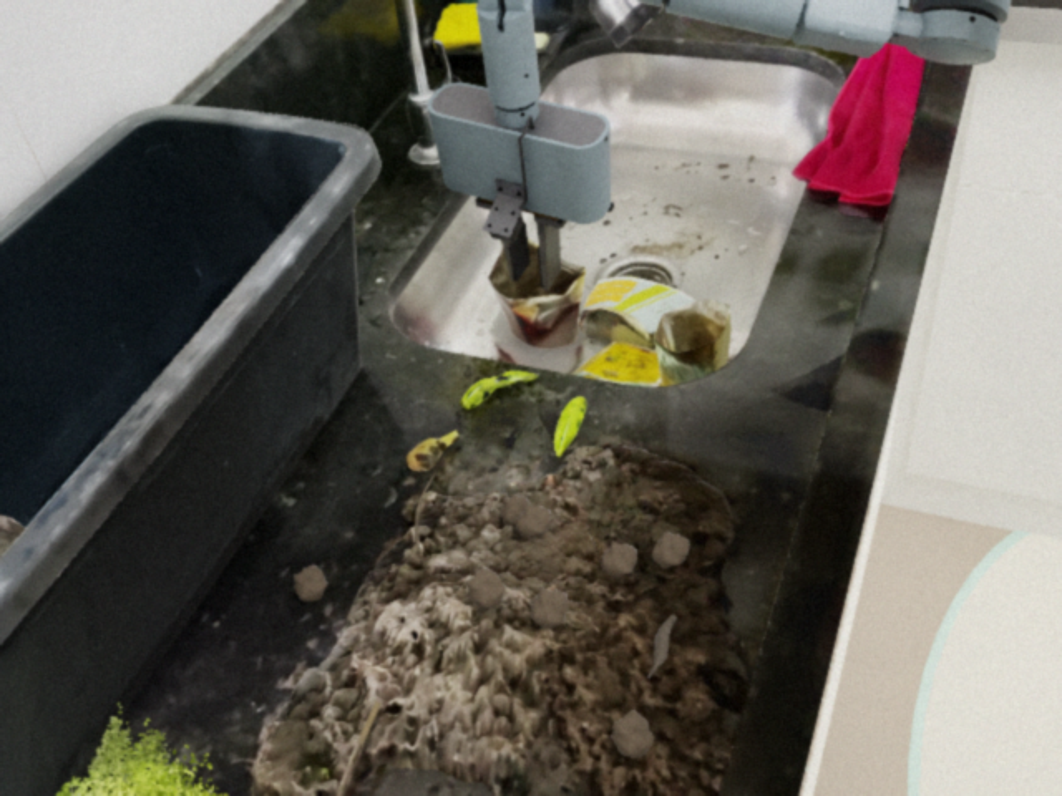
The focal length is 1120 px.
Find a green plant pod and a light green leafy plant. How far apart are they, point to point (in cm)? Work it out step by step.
Green plant pod: at (510, 377), depth ≈ 90.0 cm
Light green leafy plant: at (145, 785), depth ≈ 65.2 cm
Offset across the image ≈ 32.0 cm
Depth offset = 90.0 - 65.2 = 24.8 cm
Distance = √(offset across the image² + depth offset²) = √(32.0² + 24.8²) = 40.5 cm
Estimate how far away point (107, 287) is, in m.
0.864
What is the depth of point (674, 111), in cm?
133.8
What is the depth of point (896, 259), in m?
0.934
